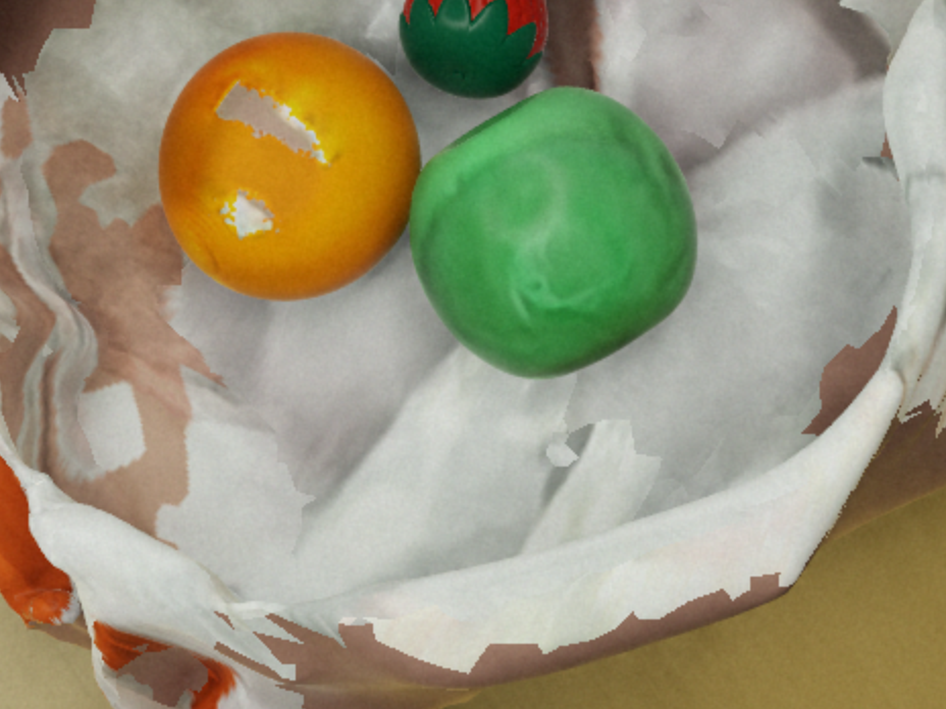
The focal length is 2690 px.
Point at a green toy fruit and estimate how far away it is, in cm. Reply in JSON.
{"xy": [543, 214], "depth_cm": 68.9}
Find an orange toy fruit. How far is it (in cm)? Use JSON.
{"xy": [241, 178], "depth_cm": 71.0}
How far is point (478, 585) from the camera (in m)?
0.597
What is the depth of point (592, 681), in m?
0.757
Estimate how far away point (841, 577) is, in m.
0.758
